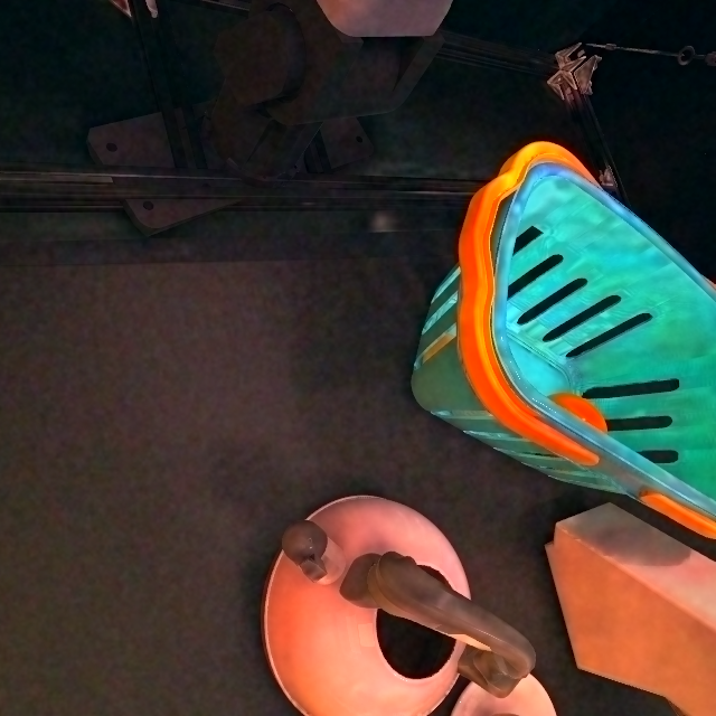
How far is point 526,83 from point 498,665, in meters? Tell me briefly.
Roughly 0.589 m in a straight line.
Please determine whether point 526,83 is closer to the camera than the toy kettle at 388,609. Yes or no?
no
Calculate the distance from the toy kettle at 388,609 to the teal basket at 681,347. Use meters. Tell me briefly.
Roughly 0.338 m.
